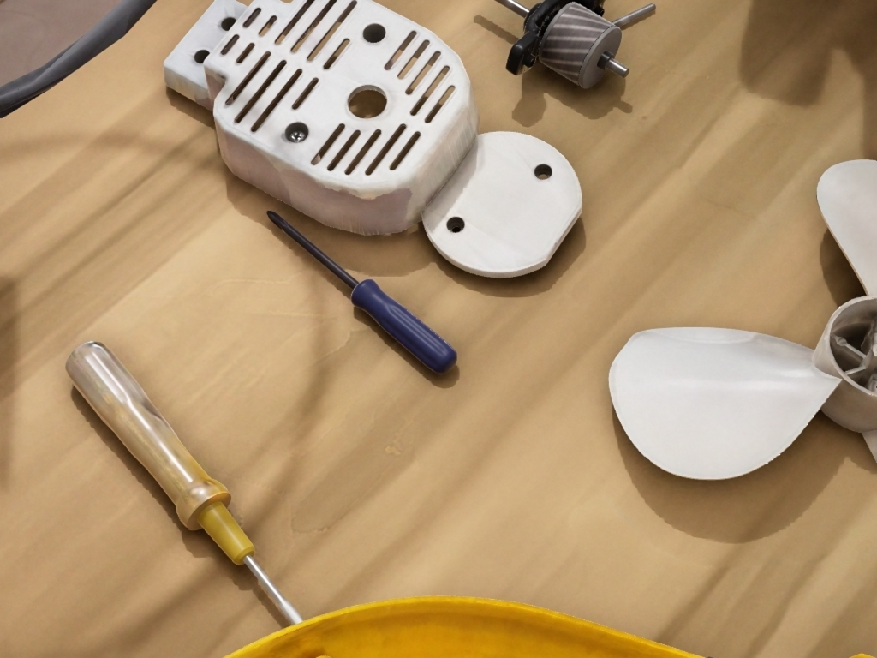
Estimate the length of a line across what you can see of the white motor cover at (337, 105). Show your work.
Actual size ≈ 15.4 cm
Endpoints: (192, 26), (567, 232)
Apparent size = sqrt((567 - 192)^2 + (232 - 26)^2) = 428 px
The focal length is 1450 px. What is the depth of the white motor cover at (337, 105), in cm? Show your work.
Distance = focal length * actual size / apparent size = 1450 * 15.4 / 428 = 52.2 cm
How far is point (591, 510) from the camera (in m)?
0.440
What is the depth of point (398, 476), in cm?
44.5
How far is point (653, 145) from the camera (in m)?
0.514
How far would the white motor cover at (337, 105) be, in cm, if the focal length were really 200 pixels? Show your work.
Distance = focal length * actual size / apparent size = 200 * 15.4 / 428 = 7.2 cm
